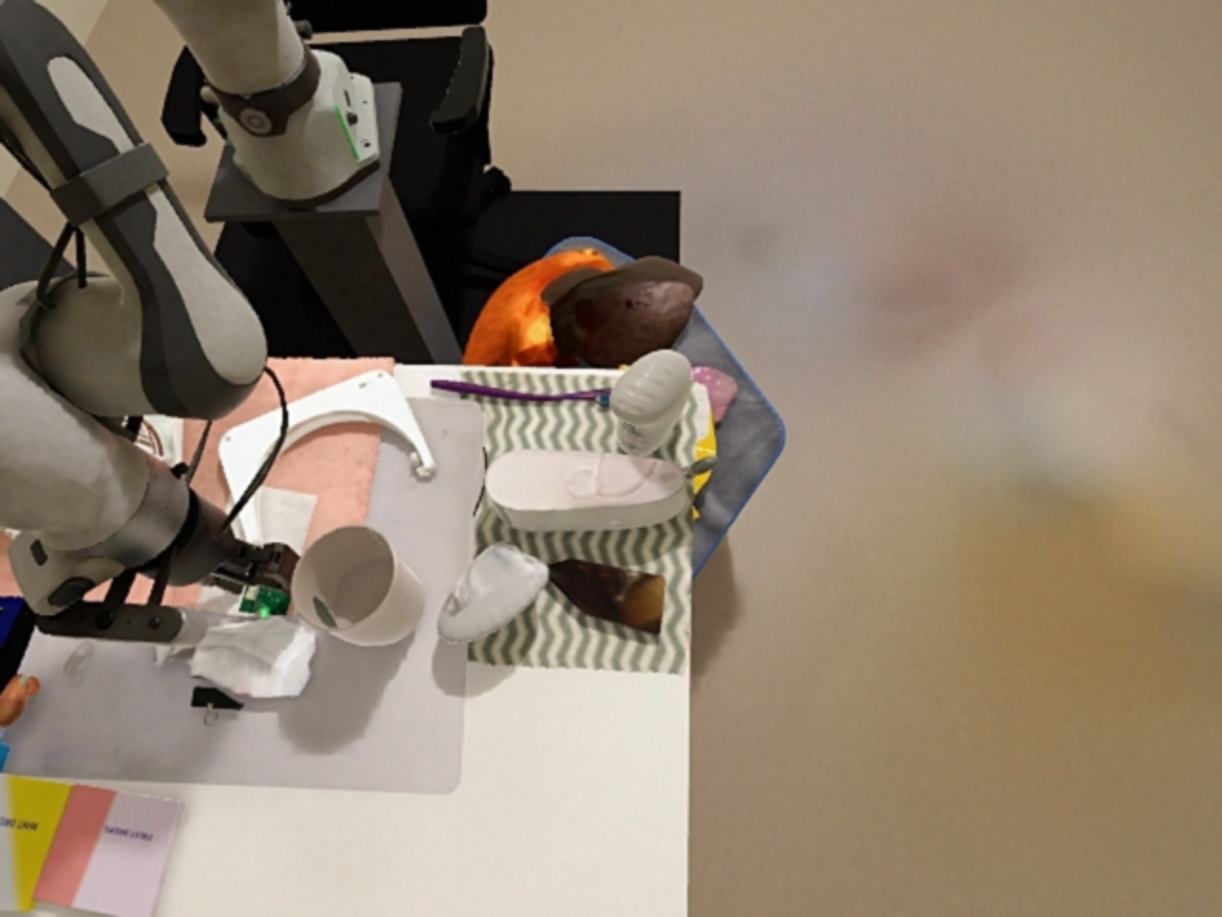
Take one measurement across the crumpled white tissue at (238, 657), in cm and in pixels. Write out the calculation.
Actual span ≈ 15.6 cm
Edge pixels: (152, 657), (311, 657)
Span in the image = 311 - 152 = 159 px
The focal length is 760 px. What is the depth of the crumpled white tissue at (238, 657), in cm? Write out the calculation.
Depth = focal length · actual span / span in the image = 760 · 15.6 / 159 = 74.6 cm
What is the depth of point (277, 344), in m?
1.790
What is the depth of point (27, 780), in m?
0.679
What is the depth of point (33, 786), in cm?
67.6
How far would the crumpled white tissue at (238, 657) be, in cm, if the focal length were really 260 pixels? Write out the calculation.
Depth = focal length · actual span / span in the image = 260 · 15.6 / 159 = 25.5 cm
